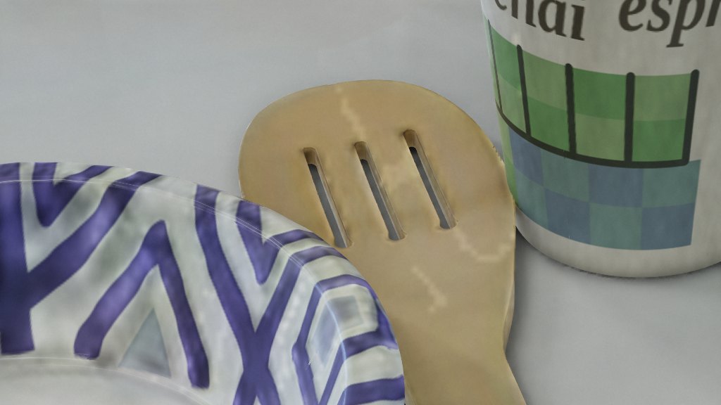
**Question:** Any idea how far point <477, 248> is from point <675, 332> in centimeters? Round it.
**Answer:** roughly 5 cm

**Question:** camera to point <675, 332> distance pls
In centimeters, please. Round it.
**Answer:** roughly 47 cm

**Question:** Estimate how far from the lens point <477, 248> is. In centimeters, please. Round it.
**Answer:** roughly 49 cm

